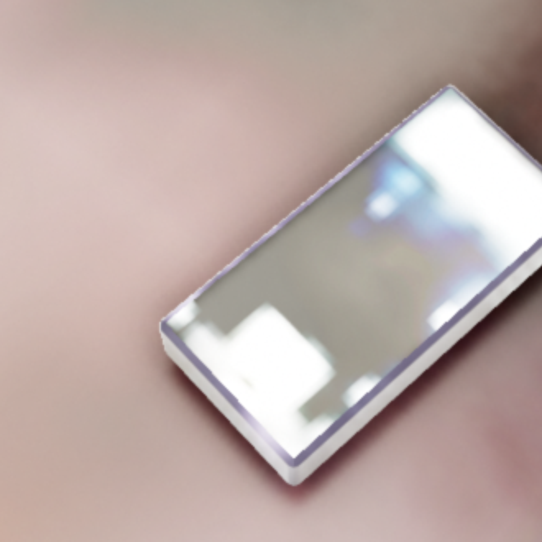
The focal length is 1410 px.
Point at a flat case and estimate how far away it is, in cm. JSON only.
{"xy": [483, 211], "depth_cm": 37.2}
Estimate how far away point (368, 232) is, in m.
0.368
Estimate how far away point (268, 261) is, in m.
0.364
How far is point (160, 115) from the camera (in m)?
0.404
